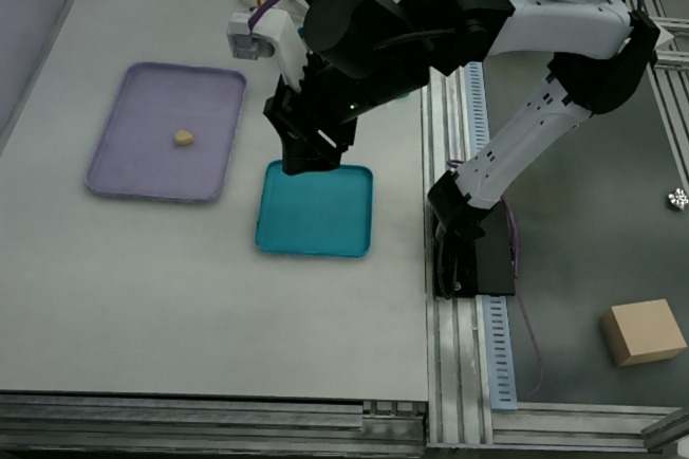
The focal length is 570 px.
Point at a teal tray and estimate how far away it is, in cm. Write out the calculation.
Location: (327, 212)
Endpoints: (260, 205), (371, 212)
Size in pixels = √((371 − 260)² + (212 − 205)²) = 111 px
Real size ≈ 18.5 cm
Depth = focal length × real size / size in pixels = 570 × 18.5 / 111 = 95.0 cm
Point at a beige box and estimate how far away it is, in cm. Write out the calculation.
Location: (628, 335)
Endpoints: (605, 338), (677, 326)
Size in pixels = √((677 − 605)² + (338 − 326)²) = 73 px
Real size ≈ 10.5 cm
Depth = focal length × real size / size in pixels = 570 × 10.5 / 73 = 82.0 cm
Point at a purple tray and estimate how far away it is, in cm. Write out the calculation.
Location: (145, 166)
Endpoints: (106, 118), (233, 147)
Size in pixels = √((233 − 106)² + (147 − 118)²) = 130 px
Real size ≈ 22.4 cm
Depth = focal length × real size / size in pixels = 570 × 22.4 / 130 = 98.2 cm
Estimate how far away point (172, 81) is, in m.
1.064
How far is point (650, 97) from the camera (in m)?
1.194
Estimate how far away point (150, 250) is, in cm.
88.5
